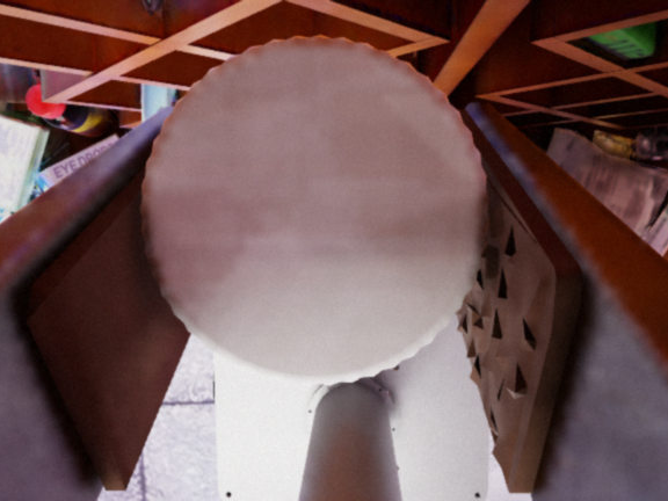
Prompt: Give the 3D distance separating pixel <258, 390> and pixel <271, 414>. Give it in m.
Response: 0.060

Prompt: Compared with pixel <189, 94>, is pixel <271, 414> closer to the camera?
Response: No

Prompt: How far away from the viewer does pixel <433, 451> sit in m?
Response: 1.122

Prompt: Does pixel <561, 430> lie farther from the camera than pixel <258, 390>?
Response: No

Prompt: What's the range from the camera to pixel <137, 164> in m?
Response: 0.063

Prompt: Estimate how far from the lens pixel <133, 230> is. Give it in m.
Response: 0.055

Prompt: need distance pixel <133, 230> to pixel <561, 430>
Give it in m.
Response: 0.044

